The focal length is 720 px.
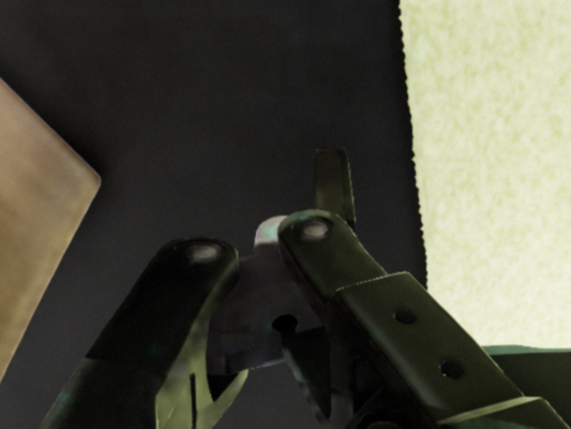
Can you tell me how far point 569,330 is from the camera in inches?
9.08

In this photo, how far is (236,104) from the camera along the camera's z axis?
0.20m

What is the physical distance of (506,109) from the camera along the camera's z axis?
0.644 ft

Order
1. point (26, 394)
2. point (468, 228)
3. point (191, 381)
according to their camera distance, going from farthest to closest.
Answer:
point (26, 394), point (468, 228), point (191, 381)

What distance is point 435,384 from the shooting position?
0.08 m

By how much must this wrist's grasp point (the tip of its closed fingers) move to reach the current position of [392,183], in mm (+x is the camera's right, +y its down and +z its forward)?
(-12, 0, 40)

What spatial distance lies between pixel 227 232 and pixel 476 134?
7.7 centimetres

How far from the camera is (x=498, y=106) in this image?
7.71 inches

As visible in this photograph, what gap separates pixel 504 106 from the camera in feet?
0.64

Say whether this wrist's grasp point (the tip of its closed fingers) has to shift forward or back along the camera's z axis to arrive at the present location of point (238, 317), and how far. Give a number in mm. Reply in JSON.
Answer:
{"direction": "back", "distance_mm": 51}

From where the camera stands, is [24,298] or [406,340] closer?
[406,340]

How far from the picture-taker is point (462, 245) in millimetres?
216

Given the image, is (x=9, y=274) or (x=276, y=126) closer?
(x=9, y=274)

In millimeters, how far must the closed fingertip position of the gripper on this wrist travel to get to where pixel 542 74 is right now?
44

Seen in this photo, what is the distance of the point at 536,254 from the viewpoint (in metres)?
0.22

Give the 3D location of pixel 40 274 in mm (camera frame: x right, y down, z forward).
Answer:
(-53, 13, 156)

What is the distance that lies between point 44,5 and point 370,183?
10.1 centimetres

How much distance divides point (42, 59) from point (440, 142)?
110mm

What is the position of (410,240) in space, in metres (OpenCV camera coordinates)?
(0.038, 0.008, 0.218)

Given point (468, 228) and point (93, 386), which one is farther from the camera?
point (468, 228)

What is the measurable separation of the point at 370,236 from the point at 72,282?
9.4 cm

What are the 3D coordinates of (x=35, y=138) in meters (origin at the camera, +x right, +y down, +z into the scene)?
(-0.065, -0.020, 0.189)

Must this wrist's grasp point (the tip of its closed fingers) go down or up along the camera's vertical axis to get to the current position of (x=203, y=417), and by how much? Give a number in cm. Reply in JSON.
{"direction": "down", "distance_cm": 4.1}

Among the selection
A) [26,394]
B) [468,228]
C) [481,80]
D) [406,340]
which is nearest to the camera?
[406,340]

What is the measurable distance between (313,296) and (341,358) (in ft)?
0.03

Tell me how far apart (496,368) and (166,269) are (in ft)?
0.18

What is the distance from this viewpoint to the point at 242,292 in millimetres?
119
